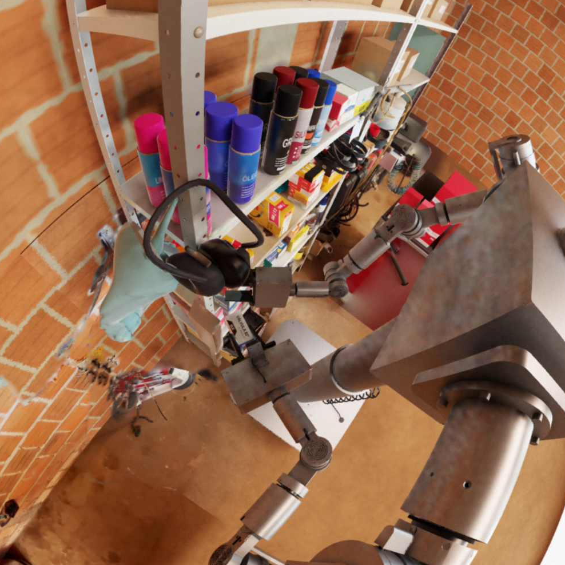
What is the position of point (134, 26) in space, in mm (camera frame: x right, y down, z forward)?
(-152, -266, 185)

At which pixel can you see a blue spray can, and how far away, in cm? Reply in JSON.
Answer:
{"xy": [239, 167], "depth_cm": 48.4}

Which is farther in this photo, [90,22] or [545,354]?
[90,22]

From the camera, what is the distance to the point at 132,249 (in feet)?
1.646

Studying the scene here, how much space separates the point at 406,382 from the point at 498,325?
0.658ft

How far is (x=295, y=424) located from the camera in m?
0.435

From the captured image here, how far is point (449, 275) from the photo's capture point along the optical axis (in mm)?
357

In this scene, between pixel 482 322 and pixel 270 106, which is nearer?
pixel 482 322

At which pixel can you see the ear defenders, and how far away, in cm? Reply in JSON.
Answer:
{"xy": [208, 262], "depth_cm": 43.9}

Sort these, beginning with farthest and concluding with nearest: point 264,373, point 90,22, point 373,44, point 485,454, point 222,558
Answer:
point 373,44
point 264,373
point 222,558
point 90,22
point 485,454

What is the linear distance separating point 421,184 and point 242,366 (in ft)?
4.723

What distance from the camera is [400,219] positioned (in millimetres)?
639

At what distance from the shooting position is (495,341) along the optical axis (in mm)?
207

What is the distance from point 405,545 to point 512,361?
0.160 metres

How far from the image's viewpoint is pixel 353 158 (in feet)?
3.290

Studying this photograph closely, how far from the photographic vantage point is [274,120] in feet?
1.640

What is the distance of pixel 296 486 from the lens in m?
0.382

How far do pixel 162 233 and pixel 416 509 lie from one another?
492 mm

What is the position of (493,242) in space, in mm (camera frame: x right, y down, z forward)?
(248, -47, 274)
